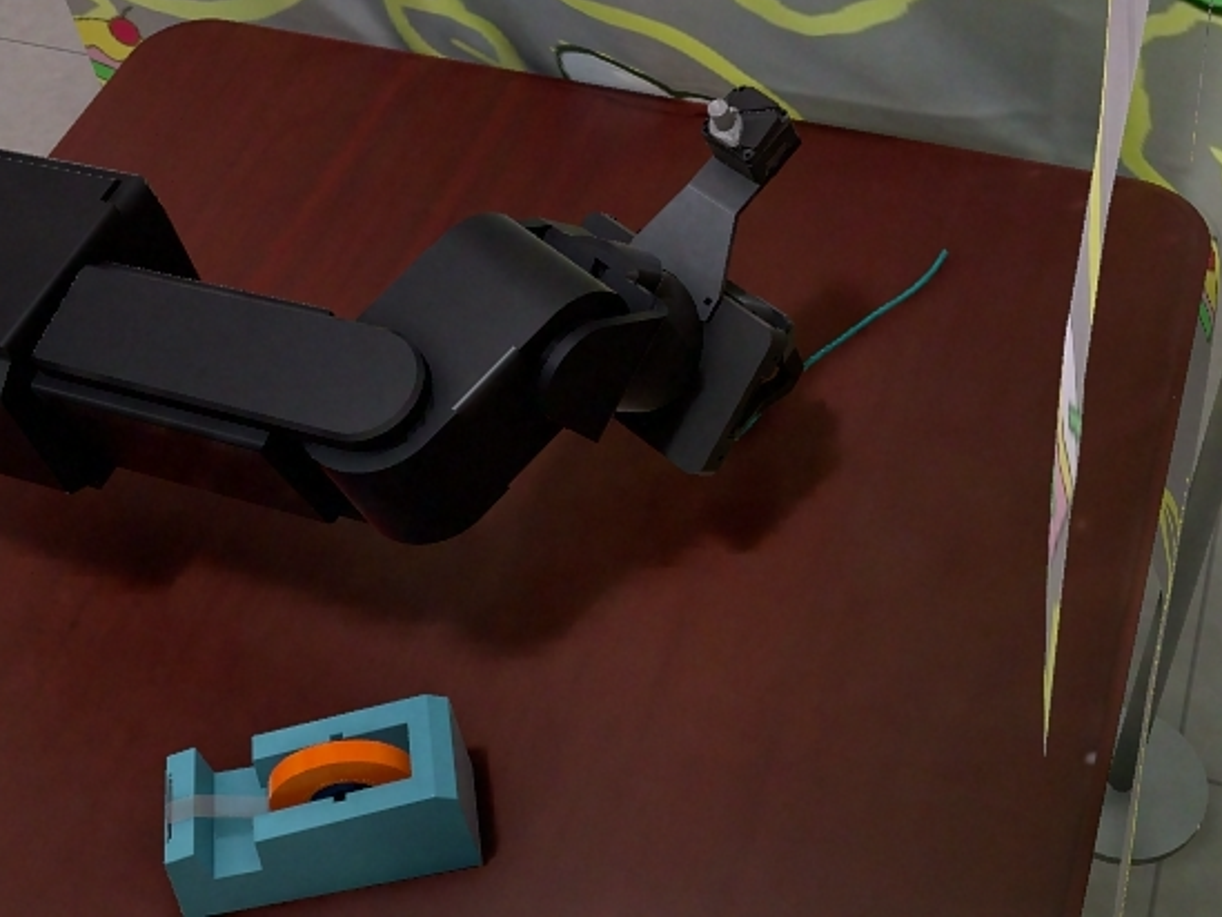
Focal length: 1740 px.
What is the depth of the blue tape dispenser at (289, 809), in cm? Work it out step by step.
Physical span ≈ 11.2 cm
Endpoints: (164, 832), (474, 776)
Span in the image = √((474 − 164)² + (832 − 776)²) = 315 px
Depth = focal length × physical span ÷ span in the image = 1740 × 11.2 ÷ 315 = 61.9 cm
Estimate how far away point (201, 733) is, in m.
0.708
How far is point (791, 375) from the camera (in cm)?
74.6
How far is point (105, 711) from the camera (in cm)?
71.7
